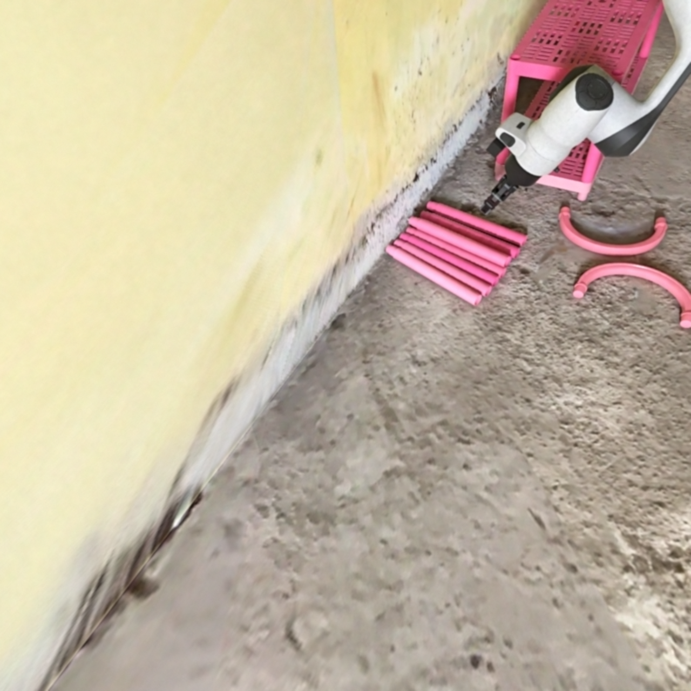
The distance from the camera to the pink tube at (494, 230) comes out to 127.0 centimeters.
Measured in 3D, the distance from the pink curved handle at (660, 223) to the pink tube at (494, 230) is 34.9 centimeters.
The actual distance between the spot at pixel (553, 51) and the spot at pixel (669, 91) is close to 28.8 centimeters.
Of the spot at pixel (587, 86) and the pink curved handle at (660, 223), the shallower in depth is the spot at pixel (587, 86).
